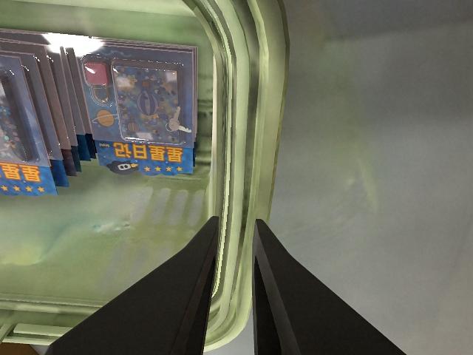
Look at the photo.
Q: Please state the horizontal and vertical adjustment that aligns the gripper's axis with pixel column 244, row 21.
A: Right by 0.1 inches and up by 3.0 inches.
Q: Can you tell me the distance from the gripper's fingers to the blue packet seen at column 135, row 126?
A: Around 6.9 inches.
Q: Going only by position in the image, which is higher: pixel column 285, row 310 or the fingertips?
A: The fingertips.
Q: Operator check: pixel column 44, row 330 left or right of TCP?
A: Left.
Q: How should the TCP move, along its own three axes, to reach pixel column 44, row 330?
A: Left by 5.2 inches, down by 4.3 inches and forward by 0.7 inches.
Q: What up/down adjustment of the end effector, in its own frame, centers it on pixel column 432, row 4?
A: Up by 3.3 inches.
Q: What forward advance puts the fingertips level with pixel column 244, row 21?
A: Around 1.0 inches.
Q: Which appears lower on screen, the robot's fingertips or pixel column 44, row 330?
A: Pixel column 44, row 330.
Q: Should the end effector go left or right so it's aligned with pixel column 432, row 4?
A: Right.
